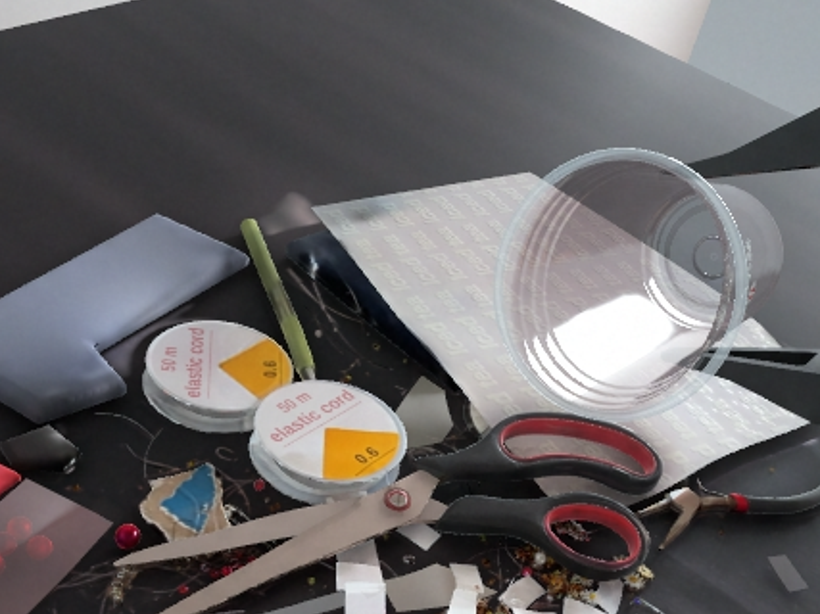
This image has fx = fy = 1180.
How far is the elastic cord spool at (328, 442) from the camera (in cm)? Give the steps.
Physical size ≈ 6.6 cm
Opposite edges: (249, 442), (406, 442)
Size in pixels = 406 - 249 = 157 px
Distance = focal length * physical size / size in pixels = 1180 * 6.6 / 157 = 49.6 cm
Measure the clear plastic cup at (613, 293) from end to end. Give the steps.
Physical size ≈ 9.1 cm
Opposite edges: (541, 393), (698, 176)
Size in pixels = sqrt((698 - 541)^2 + (393 - 176)^2) = 268 px
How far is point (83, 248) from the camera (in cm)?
57.3
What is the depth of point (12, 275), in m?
0.54
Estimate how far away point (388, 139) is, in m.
0.75
